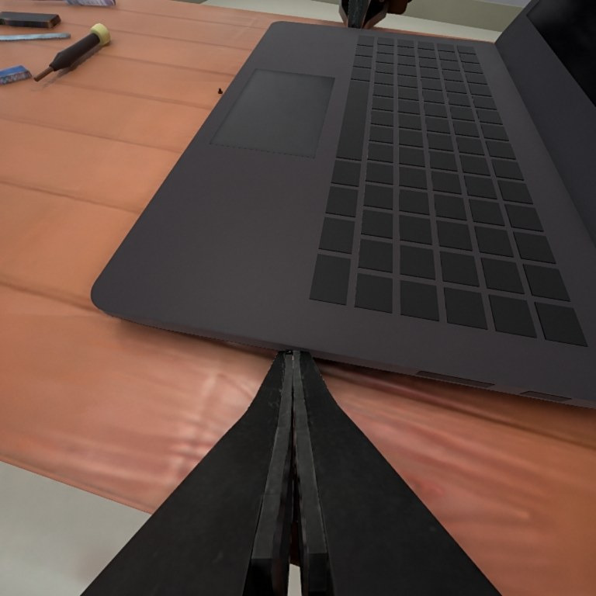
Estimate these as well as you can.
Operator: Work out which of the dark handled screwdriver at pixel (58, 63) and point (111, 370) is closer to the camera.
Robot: Point (111, 370).
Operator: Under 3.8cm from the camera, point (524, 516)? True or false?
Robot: False.
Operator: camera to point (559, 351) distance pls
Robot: Roughly 9.4cm.
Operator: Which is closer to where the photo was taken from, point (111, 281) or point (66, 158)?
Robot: Point (111, 281).
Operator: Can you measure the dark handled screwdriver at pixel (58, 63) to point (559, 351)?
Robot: Roughly 38.2cm.
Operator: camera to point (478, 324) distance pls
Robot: Roughly 9.8cm.
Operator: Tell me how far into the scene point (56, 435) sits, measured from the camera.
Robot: Roughly 9.3cm.
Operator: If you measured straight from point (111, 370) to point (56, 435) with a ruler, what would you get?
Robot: Roughly 2.5cm.
